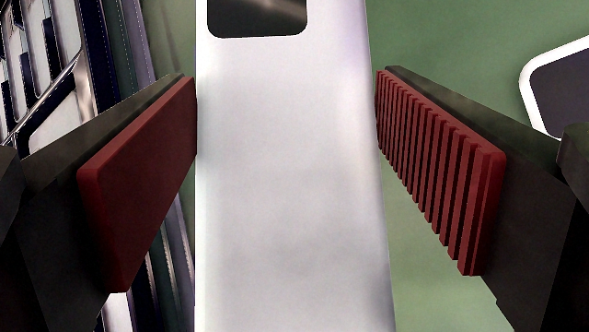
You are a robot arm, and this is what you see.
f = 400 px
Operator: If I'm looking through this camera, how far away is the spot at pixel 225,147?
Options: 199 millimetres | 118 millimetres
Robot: 118 millimetres
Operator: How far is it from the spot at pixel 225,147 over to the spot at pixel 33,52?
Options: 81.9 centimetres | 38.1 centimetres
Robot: 38.1 centimetres
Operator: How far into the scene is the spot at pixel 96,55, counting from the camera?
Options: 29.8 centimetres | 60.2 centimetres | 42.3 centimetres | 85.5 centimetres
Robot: 29.8 centimetres
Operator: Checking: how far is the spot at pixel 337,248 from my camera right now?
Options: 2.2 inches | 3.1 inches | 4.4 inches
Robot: 4.4 inches
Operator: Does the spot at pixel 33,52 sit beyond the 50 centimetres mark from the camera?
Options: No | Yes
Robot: No
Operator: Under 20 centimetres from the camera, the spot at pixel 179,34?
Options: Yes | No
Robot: No
